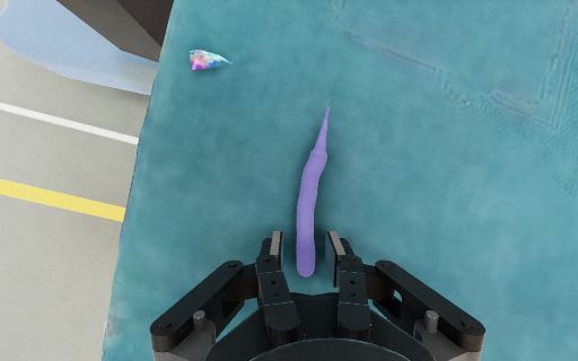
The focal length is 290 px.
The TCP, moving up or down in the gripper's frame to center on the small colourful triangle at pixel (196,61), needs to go 128 mm up.
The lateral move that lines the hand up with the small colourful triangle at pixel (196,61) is 79 mm to the left.
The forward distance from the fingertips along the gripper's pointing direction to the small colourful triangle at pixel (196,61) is 42 mm.
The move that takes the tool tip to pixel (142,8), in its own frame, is 224 mm to the left, 235 mm up and 283 mm forward.
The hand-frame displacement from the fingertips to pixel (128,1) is 227 mm to the left, 233 mm up and 250 mm forward.
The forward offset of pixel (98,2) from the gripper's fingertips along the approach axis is 255 mm.
